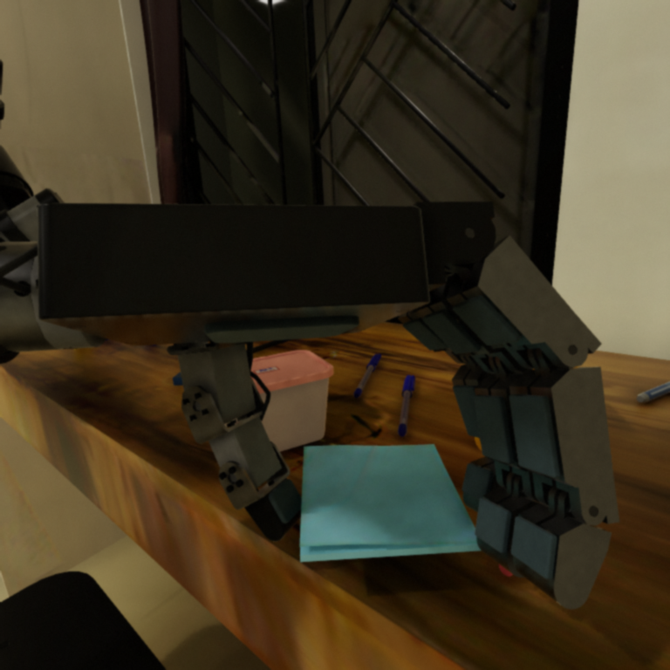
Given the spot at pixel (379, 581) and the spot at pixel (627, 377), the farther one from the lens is the spot at pixel (627, 377).
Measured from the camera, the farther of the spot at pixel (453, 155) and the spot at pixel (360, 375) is the spot at pixel (453, 155).
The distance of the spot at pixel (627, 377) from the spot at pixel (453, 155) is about 52cm.
